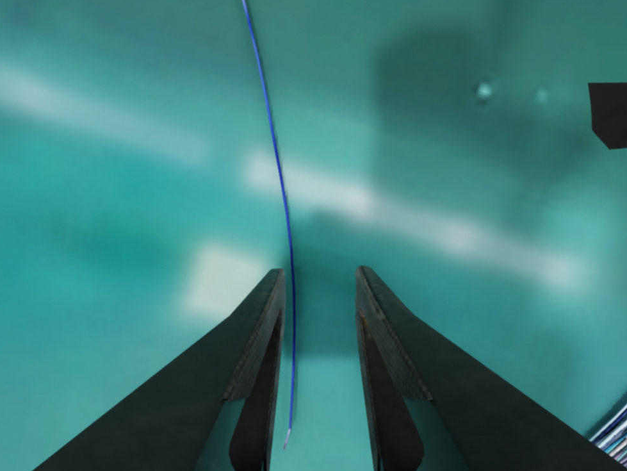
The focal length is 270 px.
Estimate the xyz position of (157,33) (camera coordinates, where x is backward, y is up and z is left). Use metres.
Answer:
(-0.123, 0.093, 0.071)

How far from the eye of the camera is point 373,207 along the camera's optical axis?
0.132 meters

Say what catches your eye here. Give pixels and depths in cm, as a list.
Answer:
- blue strand (243, 3): 11.9 cm

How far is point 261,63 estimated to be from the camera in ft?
0.411

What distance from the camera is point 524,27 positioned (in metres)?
0.125

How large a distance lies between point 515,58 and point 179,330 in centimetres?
21.0

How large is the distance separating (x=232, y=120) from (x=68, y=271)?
0.109 metres

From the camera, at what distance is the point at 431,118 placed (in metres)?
0.129

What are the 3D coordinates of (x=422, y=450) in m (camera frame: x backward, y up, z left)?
(-0.073, -0.057, -0.029)

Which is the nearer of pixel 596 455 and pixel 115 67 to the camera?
pixel 596 455

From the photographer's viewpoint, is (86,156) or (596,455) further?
(86,156)

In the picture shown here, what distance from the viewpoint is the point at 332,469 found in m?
0.146

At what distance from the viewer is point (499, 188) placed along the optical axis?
0.434 ft

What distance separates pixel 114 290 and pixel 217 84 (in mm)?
112

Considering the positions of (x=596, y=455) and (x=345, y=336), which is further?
(x=345, y=336)

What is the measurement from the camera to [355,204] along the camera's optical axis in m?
0.132

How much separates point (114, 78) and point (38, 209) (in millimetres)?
72

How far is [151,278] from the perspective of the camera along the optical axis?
5.29 inches
